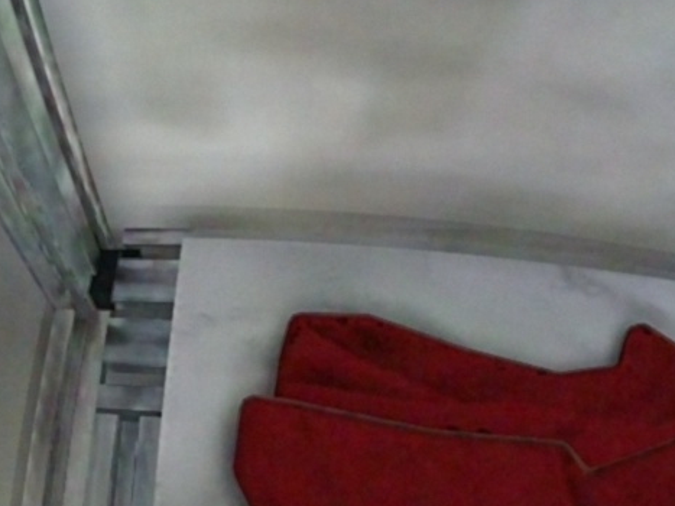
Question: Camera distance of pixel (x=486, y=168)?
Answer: 0.217m

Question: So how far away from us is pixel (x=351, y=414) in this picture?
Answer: 0.182m

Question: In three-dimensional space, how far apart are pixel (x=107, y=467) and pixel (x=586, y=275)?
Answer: 0.228m

